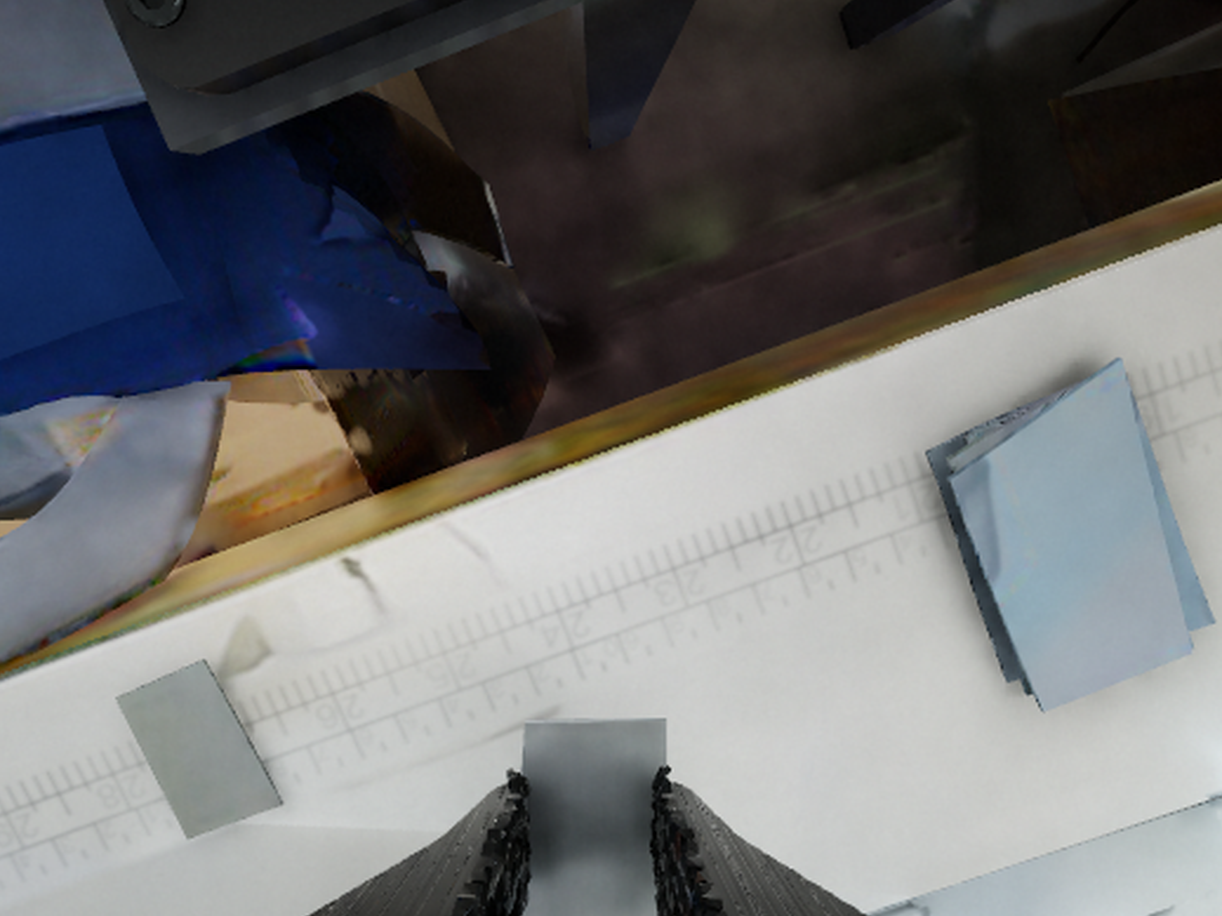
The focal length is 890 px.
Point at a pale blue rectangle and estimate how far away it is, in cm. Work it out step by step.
Position in the image: (1098, 554)
Opposite edges: (984, 572), (1155, 506)
Size in the image = sqrt((1155 - 984)^2 + (572 - 506)^2) = 183 px
Physical size: about 3.6 cm
Depth = focal length * physical size / size in the image = 890 * 3.6 / 183 = 17.5 cm
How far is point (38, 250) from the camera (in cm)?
20.5
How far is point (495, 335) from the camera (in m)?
0.680
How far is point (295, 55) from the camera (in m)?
0.149
